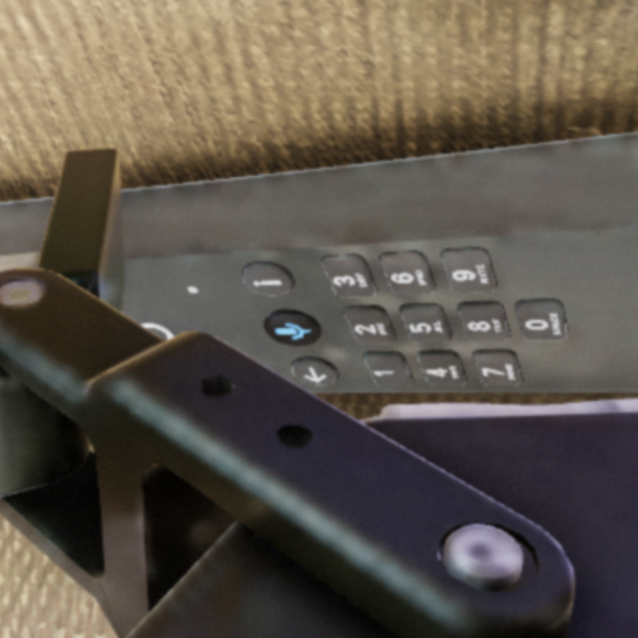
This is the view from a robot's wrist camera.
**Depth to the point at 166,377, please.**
0.09 m

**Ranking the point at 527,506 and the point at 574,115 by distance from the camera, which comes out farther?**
The point at 574,115

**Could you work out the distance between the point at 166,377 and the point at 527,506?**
0.03 m

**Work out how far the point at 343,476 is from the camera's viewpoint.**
0.08 m

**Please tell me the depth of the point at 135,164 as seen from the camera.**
0.20 m

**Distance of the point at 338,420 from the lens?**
0.09 m

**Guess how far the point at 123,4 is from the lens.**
0.16 m

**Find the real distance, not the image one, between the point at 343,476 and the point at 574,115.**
0.11 m

